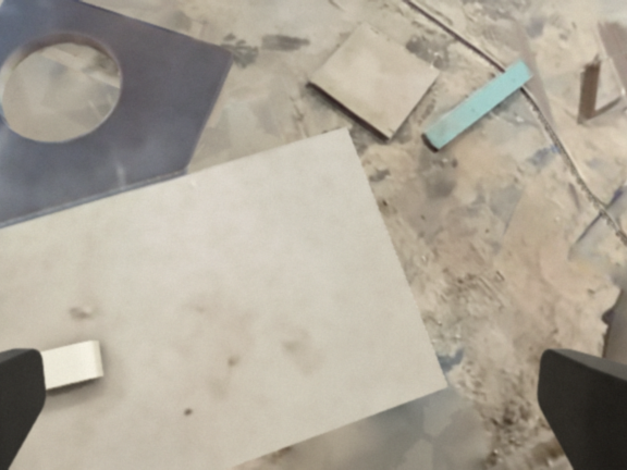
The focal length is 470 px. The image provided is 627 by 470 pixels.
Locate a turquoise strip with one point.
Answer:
[457, 122]

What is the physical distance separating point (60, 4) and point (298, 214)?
0.908 ft

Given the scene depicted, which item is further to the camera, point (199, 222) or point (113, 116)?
point (113, 116)

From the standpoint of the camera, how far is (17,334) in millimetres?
310

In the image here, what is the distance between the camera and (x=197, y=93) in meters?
0.38

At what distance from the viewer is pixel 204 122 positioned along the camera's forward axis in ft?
1.24

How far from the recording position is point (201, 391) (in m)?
0.31

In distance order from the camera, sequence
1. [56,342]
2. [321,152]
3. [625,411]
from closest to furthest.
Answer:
[625,411], [56,342], [321,152]

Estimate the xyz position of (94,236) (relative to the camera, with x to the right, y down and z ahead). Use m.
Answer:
(-0.156, 0.001, 0.330)

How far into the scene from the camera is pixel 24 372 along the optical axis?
7.4 cm

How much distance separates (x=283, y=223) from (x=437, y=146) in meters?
0.62

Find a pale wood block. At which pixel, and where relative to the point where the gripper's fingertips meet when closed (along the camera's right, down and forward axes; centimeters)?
[71,360], offset (-14.8, 5.3, 20.7)

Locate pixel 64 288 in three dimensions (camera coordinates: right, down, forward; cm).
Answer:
(-17.2, 3.7, 31.9)

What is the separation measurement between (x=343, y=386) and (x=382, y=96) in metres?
0.69

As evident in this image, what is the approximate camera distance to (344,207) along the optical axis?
1.145ft

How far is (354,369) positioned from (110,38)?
0.33 metres

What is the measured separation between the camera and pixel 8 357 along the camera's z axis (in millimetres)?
72

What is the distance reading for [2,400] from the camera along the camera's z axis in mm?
68

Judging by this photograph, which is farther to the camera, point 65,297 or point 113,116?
point 113,116
